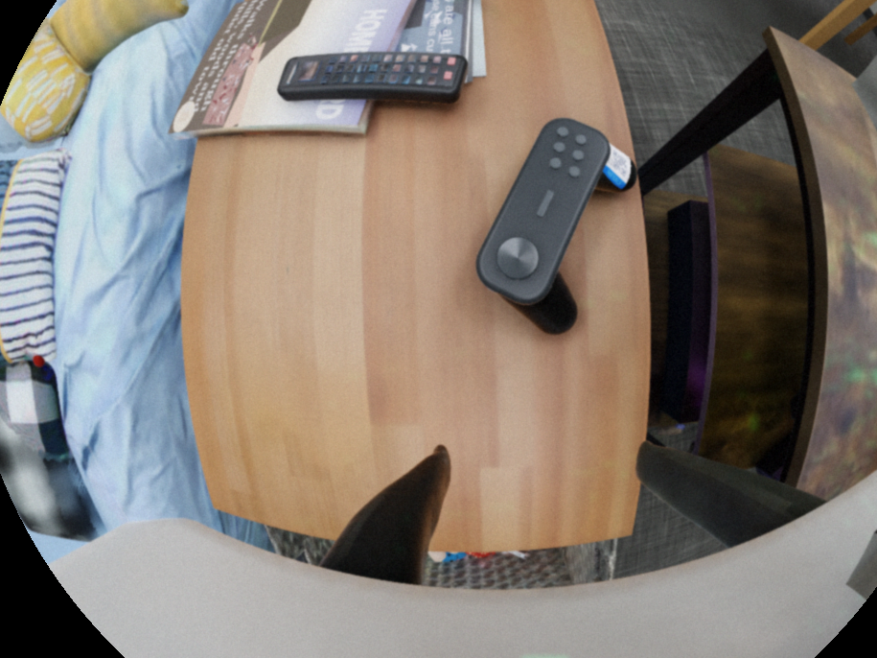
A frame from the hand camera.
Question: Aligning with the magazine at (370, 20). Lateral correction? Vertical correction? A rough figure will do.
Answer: left 13cm / up 35cm

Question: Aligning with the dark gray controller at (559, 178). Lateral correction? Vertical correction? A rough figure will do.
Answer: right 2cm / up 16cm

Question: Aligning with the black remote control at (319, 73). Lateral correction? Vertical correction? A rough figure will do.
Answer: left 17cm / up 27cm

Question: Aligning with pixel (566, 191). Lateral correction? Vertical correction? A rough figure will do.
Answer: right 3cm / up 15cm

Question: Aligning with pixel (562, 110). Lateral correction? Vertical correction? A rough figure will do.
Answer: right 4cm / up 25cm

